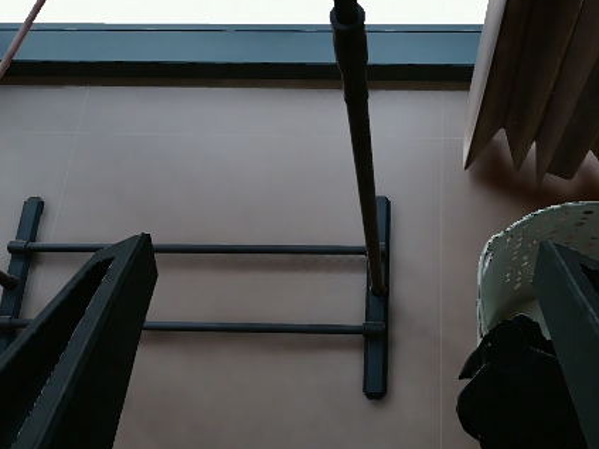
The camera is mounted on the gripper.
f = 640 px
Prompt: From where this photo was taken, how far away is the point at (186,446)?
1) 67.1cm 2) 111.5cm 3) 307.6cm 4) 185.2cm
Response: 2

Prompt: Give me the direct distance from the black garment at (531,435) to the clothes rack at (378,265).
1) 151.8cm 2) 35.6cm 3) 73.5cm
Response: 2

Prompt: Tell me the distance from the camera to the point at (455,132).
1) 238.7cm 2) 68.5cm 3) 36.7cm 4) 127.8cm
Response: 4

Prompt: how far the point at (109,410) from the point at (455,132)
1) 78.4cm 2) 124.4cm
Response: 2

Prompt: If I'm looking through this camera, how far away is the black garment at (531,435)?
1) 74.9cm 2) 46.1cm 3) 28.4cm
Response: 1

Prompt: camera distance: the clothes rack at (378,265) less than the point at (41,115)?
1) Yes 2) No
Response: 1

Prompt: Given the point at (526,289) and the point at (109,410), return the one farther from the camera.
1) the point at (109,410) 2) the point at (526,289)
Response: 2

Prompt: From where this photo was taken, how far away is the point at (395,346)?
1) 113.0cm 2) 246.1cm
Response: 1

